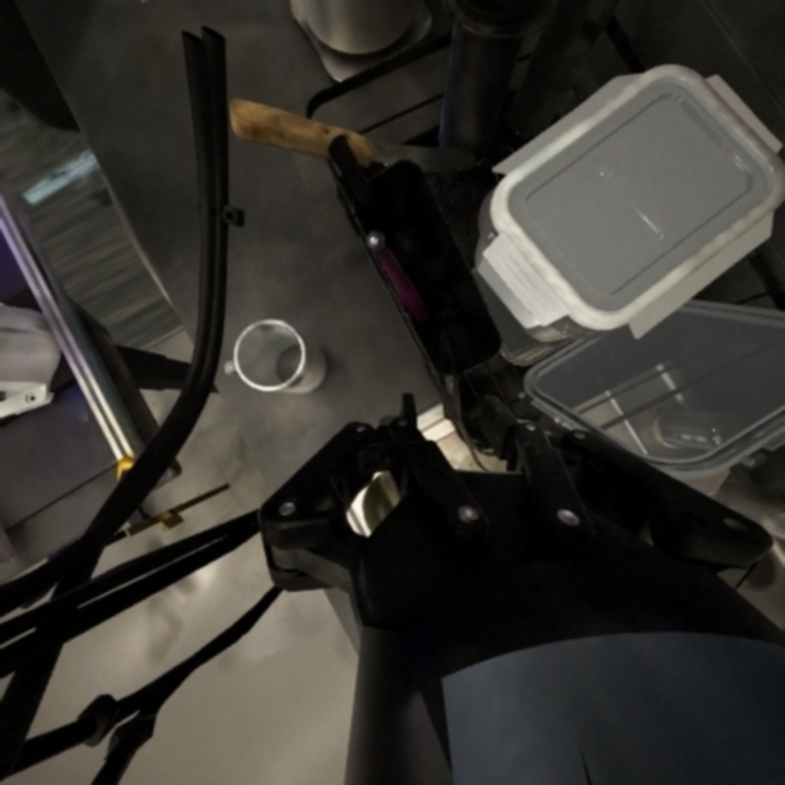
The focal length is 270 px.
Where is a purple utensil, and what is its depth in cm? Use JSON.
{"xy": [396, 273], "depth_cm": 18.2}
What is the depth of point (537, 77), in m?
0.27
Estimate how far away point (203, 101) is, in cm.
7.8
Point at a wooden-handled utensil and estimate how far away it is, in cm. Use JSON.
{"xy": [310, 135], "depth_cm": 22.5}
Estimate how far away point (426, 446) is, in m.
0.10
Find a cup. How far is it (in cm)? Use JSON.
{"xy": [302, 368], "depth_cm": 27.1}
